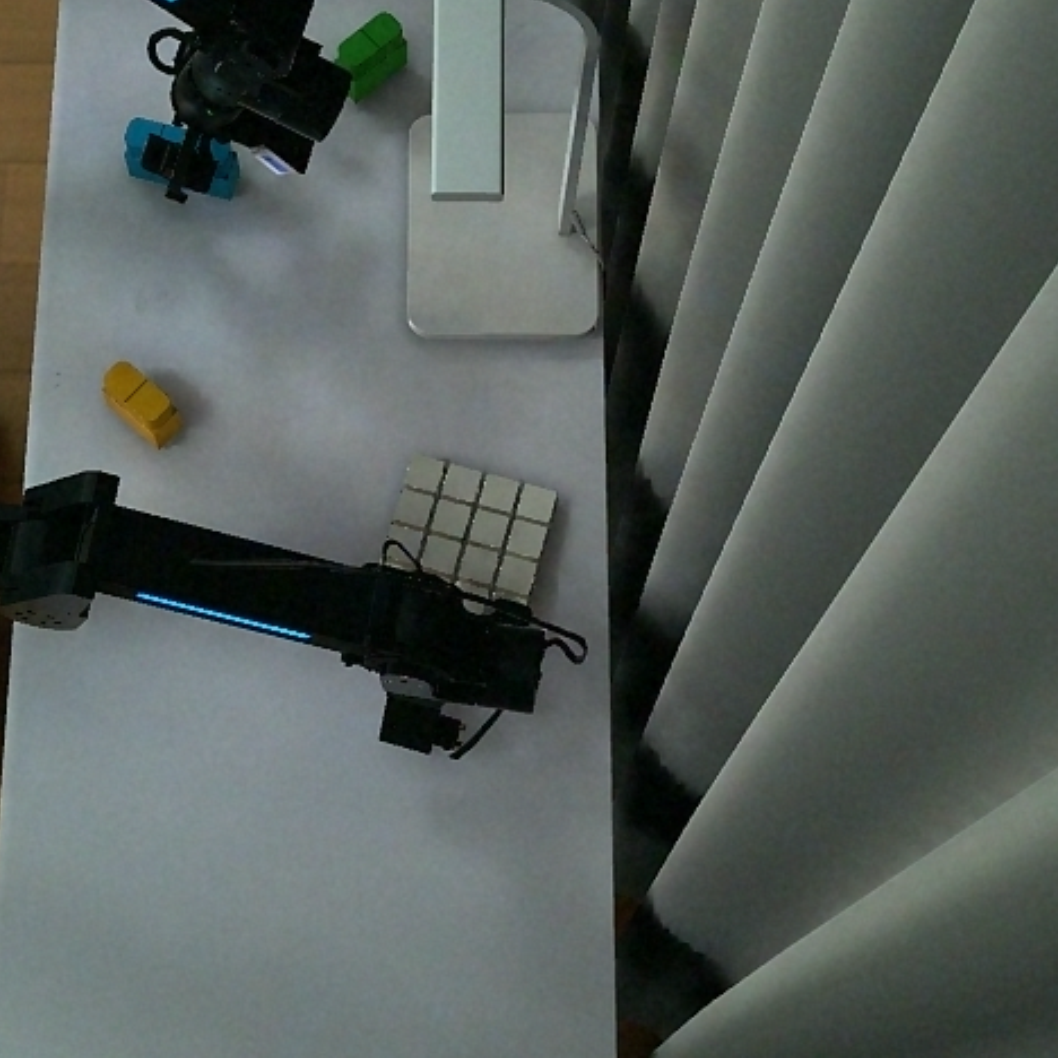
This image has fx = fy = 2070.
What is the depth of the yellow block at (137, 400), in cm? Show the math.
Physical size ≈ 8.0 cm
Edge pixels: (106, 374), (176, 433)
Size in pixels = √((176 − 106)² + (433 − 374)²) = 92 px
Distance = focal length × physical size ÷ size in pixels = 2070 × 8.0 ÷ 92 = 180.0 cm
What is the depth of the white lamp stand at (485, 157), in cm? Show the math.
Physical size ≈ 16.3 cm
Edge pixels: (409, 157), (596, 157)
Size in pixels = 596 − 409 = 187 px
Distance = focal length × physical size ÷ size in pixels = 2070 × 16.3 ÷ 187 = 180.4 cm
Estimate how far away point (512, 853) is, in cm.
163.2
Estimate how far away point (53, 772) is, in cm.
166.0
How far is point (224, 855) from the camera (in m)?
1.636
